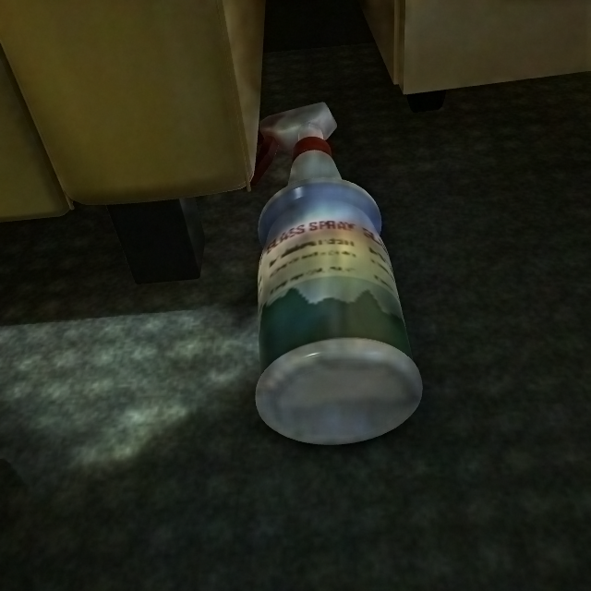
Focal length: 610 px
Find the difference in distance from the camera, the surface at 480,47 versus the surface at 291,460. [centimeters]

approx. 10.3 centimeters

What depth would a depth sensor at the camera report for the spray bottle at pixel 330,336? [centimeters]

approx. 29.4 centimeters

How far is the surface at 407,386 from where the picture was taken? [centimeters]

approx. 30.3 centimeters

distance camera the surface at 338,318
[centimeters]

approx. 30.3 centimeters

How big is the depth gap between the surface at 579,104 and the surface at 481,549? [centimeters]

approx. 28.8 centimeters

What's the depth of the surface at 378,378 in this frame? [centimeters]

approx. 29.8 centimeters

